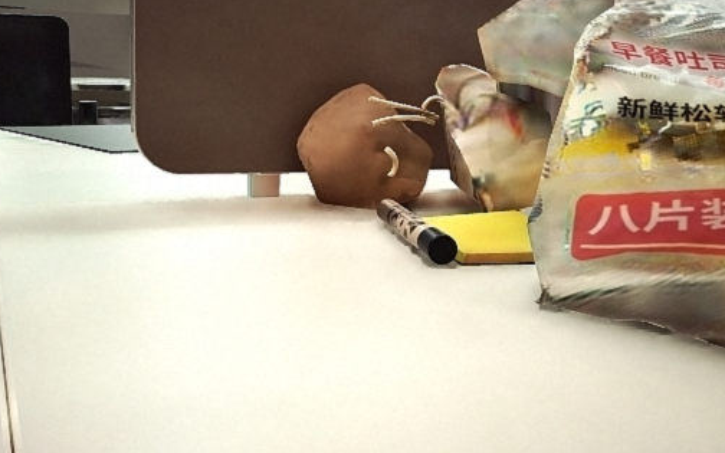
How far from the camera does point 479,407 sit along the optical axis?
0.254m

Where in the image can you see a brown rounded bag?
(371, 151)

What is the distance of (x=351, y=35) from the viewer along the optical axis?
651mm

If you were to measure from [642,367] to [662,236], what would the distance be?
6.2 cm

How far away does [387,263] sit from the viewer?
43.8cm

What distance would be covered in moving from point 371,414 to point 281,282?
15.5cm

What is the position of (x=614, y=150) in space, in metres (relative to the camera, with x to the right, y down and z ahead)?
(0.110, -0.033, 0.360)

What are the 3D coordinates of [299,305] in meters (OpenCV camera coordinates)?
(-0.027, 0.034, 0.355)

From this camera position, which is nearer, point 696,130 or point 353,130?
point 696,130

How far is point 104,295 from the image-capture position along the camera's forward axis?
36.1cm

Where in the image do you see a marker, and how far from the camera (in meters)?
(425, 240), 0.441 meters

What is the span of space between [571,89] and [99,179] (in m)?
0.468

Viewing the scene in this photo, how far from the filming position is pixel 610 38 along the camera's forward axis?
41.5cm

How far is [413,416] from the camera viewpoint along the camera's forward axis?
0.805 ft

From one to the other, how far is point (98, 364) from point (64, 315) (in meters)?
0.061

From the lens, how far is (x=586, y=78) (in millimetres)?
378

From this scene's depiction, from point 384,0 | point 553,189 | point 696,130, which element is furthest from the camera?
point 384,0

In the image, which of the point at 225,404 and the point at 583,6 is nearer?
the point at 225,404

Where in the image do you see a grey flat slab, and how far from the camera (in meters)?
(65,134), 1.102 meters

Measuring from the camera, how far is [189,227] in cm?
51.6
